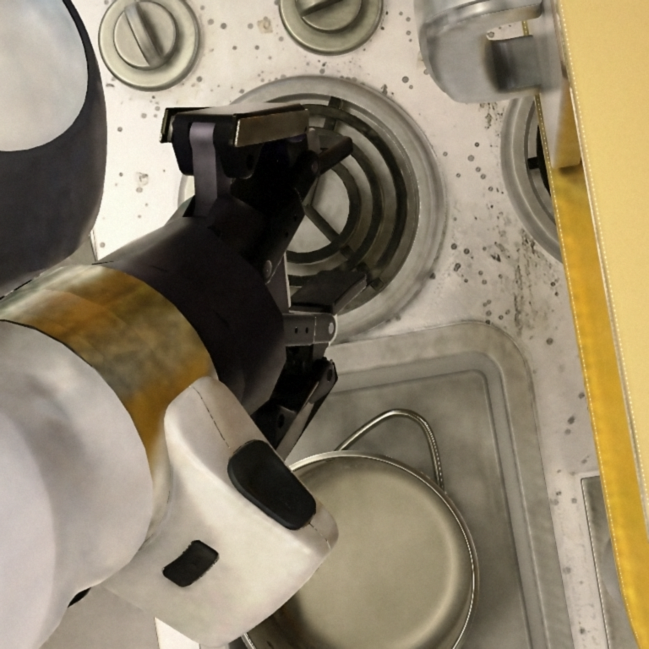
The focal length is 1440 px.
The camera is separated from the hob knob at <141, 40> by 72.4 cm.
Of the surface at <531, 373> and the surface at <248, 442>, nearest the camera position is the surface at <248, 442>.
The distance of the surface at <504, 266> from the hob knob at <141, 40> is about 21.4 cm.
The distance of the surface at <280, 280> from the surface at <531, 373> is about 21.0 cm.
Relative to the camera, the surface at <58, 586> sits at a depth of 37.7 cm.
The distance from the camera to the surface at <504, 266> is 71.7 cm.
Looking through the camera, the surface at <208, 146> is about 50.7 cm away.
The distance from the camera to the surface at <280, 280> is 54.6 cm.
